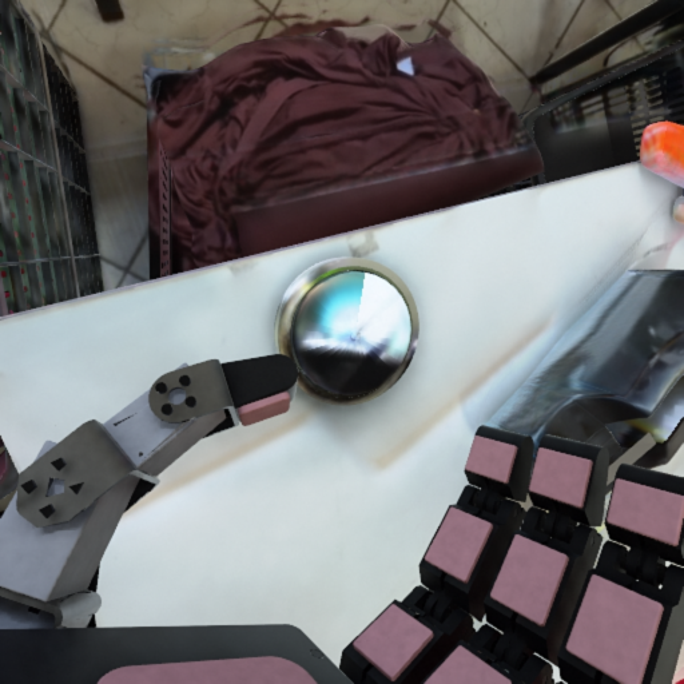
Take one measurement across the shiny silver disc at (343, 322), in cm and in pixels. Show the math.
Physical span ≈ 9.1 cm
Endpoints: (310, 268), (386, 391)
Span in the image = √((386 − 310)² + (391 − 268)²) = 145 px
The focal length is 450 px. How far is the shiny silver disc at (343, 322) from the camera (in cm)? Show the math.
Depth = focal length × physical span / span in the image = 450 × 9.1 / 145 = 28.2 cm
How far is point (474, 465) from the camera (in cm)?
23.2
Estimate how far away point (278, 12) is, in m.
0.96
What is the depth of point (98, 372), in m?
0.24
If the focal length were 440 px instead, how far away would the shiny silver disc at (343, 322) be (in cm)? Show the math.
Depth = focal length × physical span / span in the image = 440 × 9.1 / 145 = 27.6 cm
